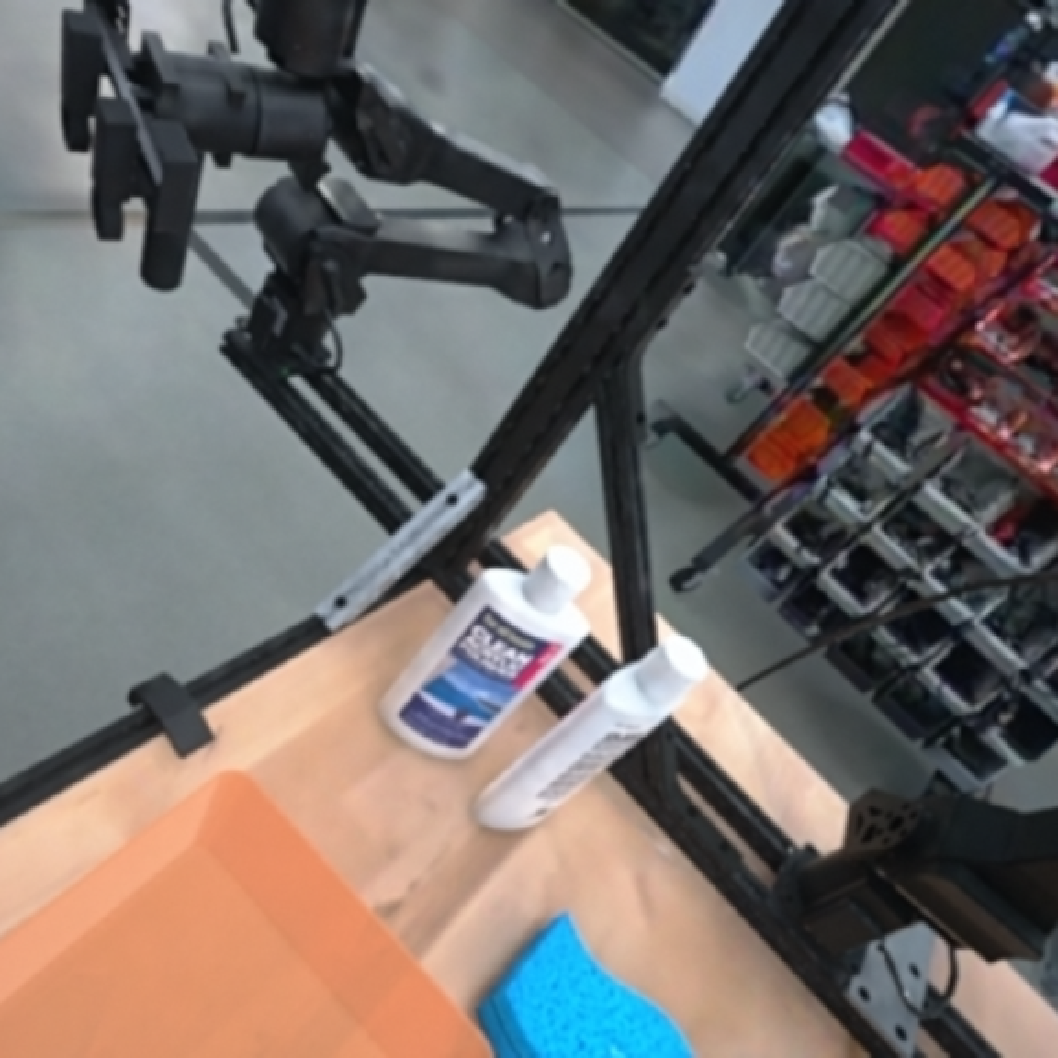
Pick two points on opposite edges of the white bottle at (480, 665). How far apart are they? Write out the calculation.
Actual size ≈ 6.9 cm
Edge pixels: (437, 631), (523, 700)
Size in the image = √((523 - 437)² + (700 - 631)²) = 110 px
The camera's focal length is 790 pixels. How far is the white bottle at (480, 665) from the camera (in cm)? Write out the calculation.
Distance from the camera = focal length · actual size / size in the image = 790 · 6.9 / 110 = 49.6 cm
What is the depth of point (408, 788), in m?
0.495
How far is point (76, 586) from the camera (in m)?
1.429
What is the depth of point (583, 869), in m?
0.514
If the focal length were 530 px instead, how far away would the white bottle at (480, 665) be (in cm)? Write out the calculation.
Distance from the camera = focal length · actual size / size in the image = 530 · 6.9 / 110 = 33.2 cm
